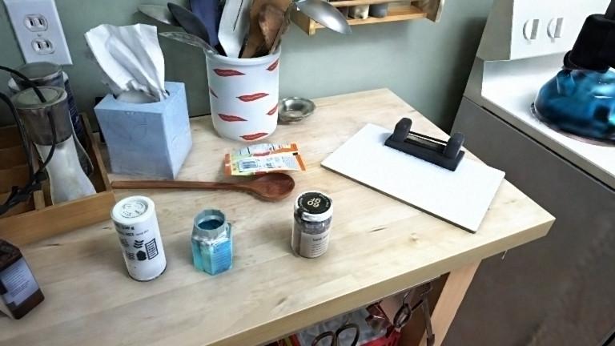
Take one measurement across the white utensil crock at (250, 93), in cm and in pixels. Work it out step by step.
Physical span ≈ 13.3 cm
Endpoints: (209, 93), (277, 93)
Span in pixels = 277 − 209 = 68 px
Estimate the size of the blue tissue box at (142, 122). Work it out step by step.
Physical span ≈ 14.8 cm
Endpoints: (138, 90), (149, 176)
Span in pixels = √((149 − 138)² + (176 − 90)²) = 87 px
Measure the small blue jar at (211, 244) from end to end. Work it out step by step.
Physical span ≈ 9.1 cm
Endpoints: (211, 209), (211, 275)
Span in pixels = 275 − 209 = 66 px
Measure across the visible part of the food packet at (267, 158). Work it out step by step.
Physical span ≈ 13.7 cm
Endpoints: (225, 161), (300, 156)
Span in pixels = √((300 − 225)² + (161 − 156)²) = 75 px
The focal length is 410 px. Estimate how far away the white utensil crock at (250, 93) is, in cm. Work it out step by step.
Distance from the camera = focal length × physical span ÷ span in pixels = 410 × 13.3 ÷ 68 = 80.2 cm
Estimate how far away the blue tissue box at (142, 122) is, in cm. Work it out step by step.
Distance from the camera = focal length × physical span ÷ span in pixels = 410 × 14.8 ÷ 87 = 69.7 cm
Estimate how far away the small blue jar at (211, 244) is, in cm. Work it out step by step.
Distance from the camera = focal length × physical span ÷ span in pixels = 410 × 9.1 ÷ 66 = 56.5 cm
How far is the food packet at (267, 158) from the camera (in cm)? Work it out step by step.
Distance from the camera = focal length × physical span ÷ span in pixels = 410 × 13.7 ÷ 75 = 74.9 cm
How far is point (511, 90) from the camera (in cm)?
109.8
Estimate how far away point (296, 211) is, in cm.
56.2
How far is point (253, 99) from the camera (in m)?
0.773
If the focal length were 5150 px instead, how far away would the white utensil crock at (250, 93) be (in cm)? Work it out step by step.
Distance from the camera = focal length × physical span ÷ span in pixels = 5150 × 13.3 ÷ 68 = 1007.3 cm
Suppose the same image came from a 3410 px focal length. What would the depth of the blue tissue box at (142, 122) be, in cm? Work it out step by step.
Distance from the camera = focal length × physical span ÷ span in pixels = 3410 × 14.8 ÷ 87 = 580.1 cm
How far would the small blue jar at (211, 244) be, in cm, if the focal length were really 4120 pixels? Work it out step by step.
Distance from the camera = focal length × physical span ÷ span in pixels = 4120 × 9.1 ÷ 66 = 568.1 cm
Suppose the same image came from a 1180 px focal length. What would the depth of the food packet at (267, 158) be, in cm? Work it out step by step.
Distance from the camera = focal length × physical span ÷ span in pixels = 1180 × 13.7 ÷ 75 = 215.5 cm
